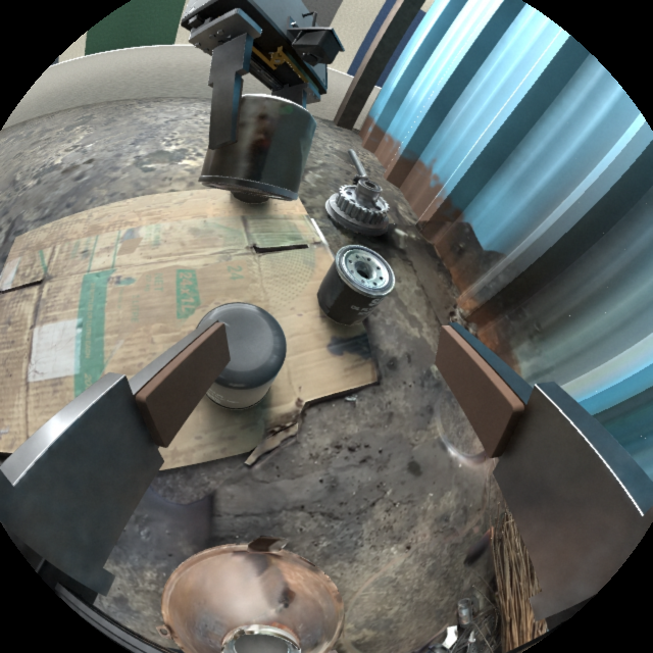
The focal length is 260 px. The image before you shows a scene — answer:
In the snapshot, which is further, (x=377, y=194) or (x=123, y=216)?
(x=377, y=194)

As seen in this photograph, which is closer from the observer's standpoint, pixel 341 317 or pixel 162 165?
pixel 341 317

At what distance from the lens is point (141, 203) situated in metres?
0.272

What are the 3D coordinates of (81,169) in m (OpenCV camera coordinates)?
(-0.443, -0.283, 0.261)

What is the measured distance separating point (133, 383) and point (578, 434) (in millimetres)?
86

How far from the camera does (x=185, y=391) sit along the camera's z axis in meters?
0.060

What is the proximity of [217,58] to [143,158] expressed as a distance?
0.385m

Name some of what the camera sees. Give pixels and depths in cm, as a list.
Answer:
- grey gear pulley (356,208): 36.5 cm
- worn oil filter (267,123): 10.9 cm

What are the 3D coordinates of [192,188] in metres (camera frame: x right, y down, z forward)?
(-0.204, -0.210, 0.324)

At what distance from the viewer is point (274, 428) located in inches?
8.29

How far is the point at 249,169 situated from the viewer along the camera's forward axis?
0.119 metres

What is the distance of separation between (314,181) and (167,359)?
48.2 centimetres

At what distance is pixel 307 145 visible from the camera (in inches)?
5.27

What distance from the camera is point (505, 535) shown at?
186 millimetres

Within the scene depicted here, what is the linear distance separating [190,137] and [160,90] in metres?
0.688

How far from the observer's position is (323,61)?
0.114m

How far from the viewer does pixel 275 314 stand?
26.8 centimetres

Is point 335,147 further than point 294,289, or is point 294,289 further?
point 335,147
